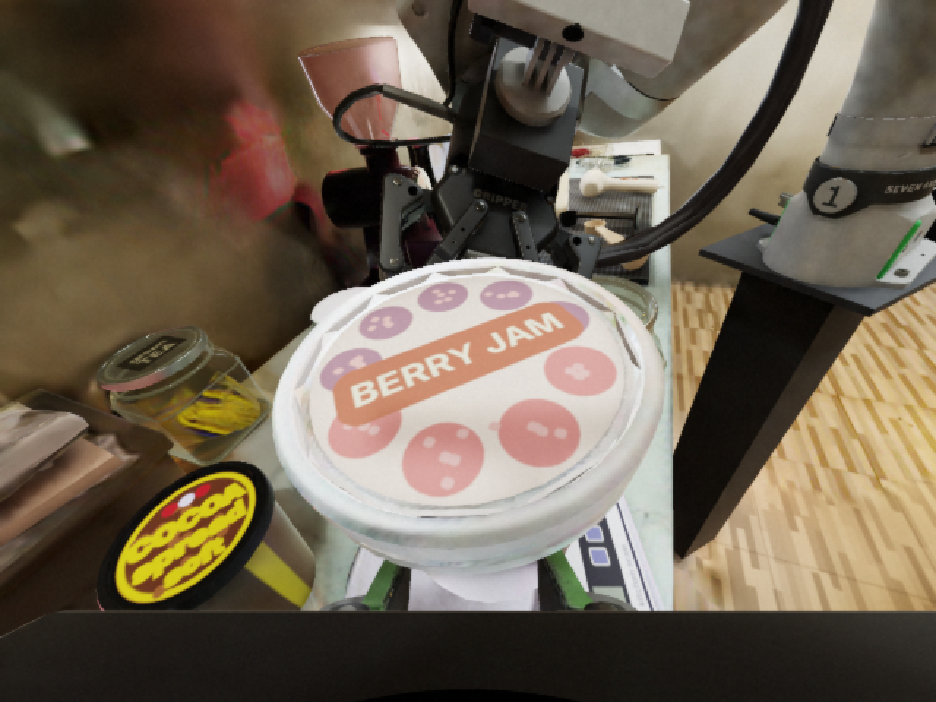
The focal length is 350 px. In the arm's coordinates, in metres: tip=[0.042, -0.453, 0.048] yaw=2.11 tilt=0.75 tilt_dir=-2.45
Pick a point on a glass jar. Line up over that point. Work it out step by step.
Glass jar: at (220, 421)
Spot straight below the gripper: (503, 660)
Error right in the image ≈ -0.298 m
Error up in the image ≈ 0.207 m
Image right, in the arm's axes = (cos(yaw), sin(yaw)) = (cos(2.11), sin(2.11)) = (-0.513, 0.858)
Image up, in the arm's axes = (-sin(yaw), cos(yaw)) = (-0.858, -0.513)
Move = error right * image right + error up * image up = -0.298 * (-0.513, 0.858) + 0.207 * (-0.858, -0.513) = (-0.025, -0.362) m
Goal = tip + move = (0.042, -0.453) + (-0.025, -0.362) = (0.017, -0.815) m
Length of the move = sqrt((-0.025)^2 + (-0.362)^2) = 0.363 m
Lined up to begin with (within 0.02 m)? 0.363 >= 0.02, so no
